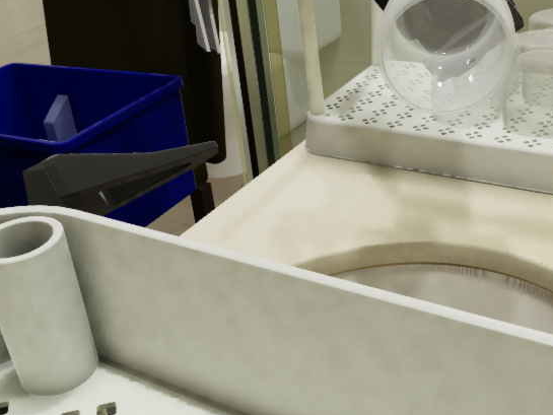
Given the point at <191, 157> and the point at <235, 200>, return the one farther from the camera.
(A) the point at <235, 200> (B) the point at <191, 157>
(A) the point at <235, 200>
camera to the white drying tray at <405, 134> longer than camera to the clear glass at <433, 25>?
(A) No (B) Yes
(B) Yes
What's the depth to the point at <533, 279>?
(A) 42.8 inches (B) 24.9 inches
(B) 24.9 inches
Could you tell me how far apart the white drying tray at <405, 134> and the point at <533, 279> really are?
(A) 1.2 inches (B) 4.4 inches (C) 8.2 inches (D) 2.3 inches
(C) 8.2 inches
